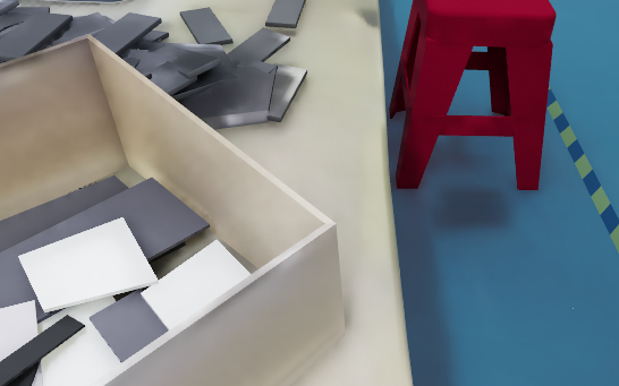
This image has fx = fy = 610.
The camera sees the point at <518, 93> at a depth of 51.9 inches.
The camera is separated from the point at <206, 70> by 15.6 inches.
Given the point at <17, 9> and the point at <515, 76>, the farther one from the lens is the point at <515, 76>.
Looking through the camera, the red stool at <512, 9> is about 48.2 inches away.
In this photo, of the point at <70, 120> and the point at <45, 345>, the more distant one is the point at <70, 120>.
